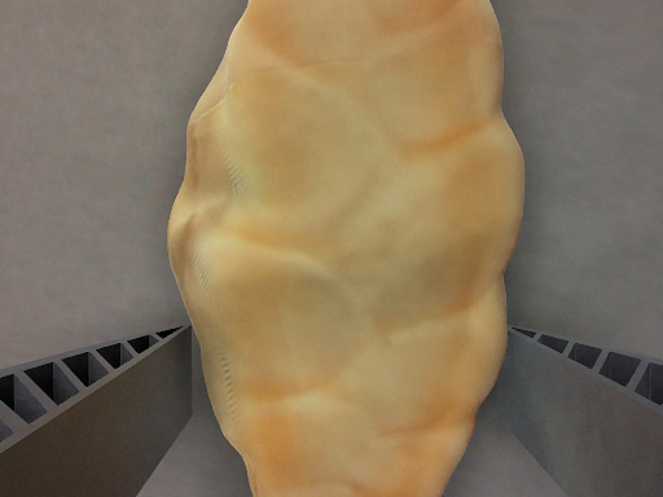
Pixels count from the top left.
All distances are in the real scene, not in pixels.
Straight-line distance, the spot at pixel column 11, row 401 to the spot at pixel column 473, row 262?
approx. 91 millimetres

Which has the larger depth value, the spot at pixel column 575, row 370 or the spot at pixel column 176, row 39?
the spot at pixel column 176, row 39

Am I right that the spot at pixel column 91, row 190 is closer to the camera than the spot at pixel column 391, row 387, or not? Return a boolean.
false

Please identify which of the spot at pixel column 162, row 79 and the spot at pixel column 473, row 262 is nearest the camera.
the spot at pixel column 473, row 262

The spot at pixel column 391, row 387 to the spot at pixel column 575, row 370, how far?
approx. 35 millimetres

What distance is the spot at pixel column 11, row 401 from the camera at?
approx. 73 millimetres

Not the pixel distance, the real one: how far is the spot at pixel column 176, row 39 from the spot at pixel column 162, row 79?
approx. 12 millimetres

